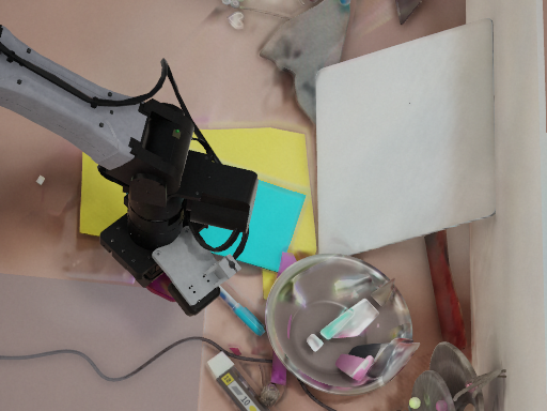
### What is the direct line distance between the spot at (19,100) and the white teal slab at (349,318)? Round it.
Straight-line distance, the spot at (19,100) to the white teal slab at (349,318): 0.6 m.

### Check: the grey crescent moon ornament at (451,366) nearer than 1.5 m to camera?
No.

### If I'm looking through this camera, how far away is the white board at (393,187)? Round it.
The white board at (393,187) lies at roughly 2.3 m from the camera.

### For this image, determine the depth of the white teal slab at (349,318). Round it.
The distance between the lens and the white teal slab at (349,318) is 2.3 m.

